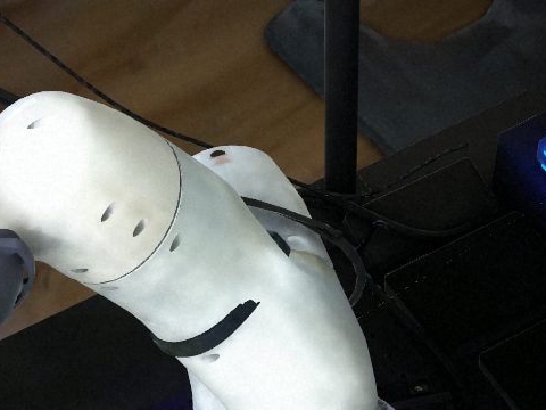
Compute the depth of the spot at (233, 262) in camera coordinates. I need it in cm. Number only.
145
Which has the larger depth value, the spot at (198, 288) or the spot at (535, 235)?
spot at (535, 235)
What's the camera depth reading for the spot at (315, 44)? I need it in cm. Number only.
325
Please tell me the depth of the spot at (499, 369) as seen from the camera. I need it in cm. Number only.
194
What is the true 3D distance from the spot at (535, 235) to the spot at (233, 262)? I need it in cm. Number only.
63
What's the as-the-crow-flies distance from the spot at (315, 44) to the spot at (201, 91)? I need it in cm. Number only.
19
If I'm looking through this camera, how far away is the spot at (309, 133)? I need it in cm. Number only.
316
